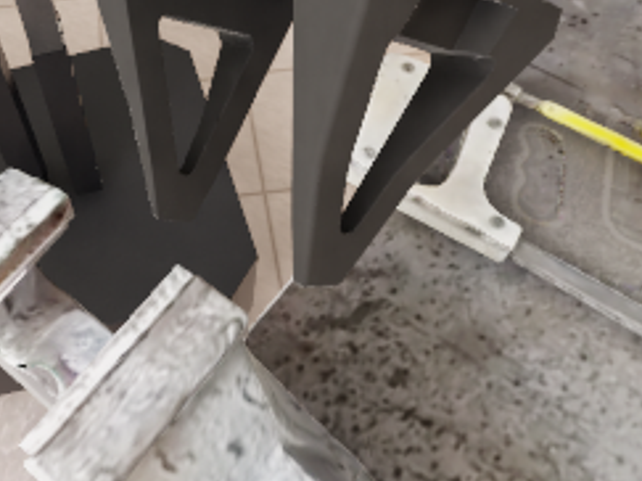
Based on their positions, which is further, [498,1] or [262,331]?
[262,331]

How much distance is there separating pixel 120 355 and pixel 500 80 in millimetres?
181

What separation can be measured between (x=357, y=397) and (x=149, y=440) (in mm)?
181

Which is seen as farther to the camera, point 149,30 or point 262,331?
point 262,331

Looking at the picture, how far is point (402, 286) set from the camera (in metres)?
0.47

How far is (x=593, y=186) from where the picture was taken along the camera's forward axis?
0.53m

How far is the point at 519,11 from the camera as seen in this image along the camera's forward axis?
166 millimetres

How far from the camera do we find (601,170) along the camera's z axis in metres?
0.53

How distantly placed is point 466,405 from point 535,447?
0.130ft

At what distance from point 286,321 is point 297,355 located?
23 mm

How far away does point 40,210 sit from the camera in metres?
0.31

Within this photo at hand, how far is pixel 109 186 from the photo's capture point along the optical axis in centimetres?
123.4

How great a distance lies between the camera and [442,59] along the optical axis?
0.18 meters

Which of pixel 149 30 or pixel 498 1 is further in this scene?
pixel 149 30

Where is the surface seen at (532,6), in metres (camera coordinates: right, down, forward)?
(0.041, -0.049, 0.169)

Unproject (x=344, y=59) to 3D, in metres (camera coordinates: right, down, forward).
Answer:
(0.003, -0.035, 0.143)

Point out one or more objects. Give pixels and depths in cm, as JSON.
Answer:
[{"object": "hacksaw", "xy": [476, 225], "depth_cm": 47.5}, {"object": "grey bench vice", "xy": [125, 445], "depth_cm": 26.8}]

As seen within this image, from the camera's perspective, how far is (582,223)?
1.674ft
